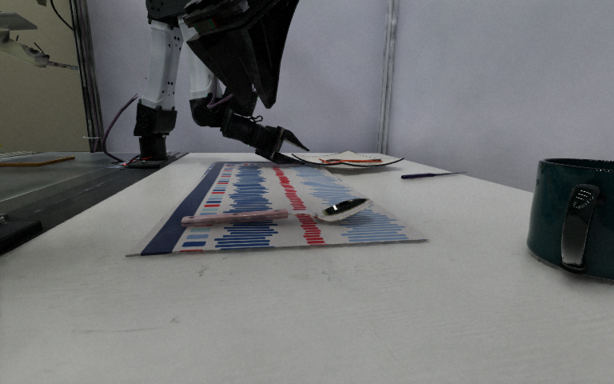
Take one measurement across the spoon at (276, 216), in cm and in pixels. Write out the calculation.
Physical size ~ 20.3 cm
Edge pixels: (184, 226), (366, 207)
Apparent size = sqrt((366 - 184)**2 + (226 - 207)**2) = 183 px
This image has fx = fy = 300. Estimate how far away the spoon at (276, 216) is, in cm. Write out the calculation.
Distance from the camera = focal length * physical size / apparent size = 300 * 20.3 / 183 = 33.3 cm
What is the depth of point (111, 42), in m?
1.010
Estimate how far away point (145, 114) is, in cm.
73.7
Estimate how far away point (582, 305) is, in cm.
20.1
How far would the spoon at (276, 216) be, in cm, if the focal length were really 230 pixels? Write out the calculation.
Distance from the camera = focal length * physical size / apparent size = 230 * 20.3 / 183 = 25.5 cm
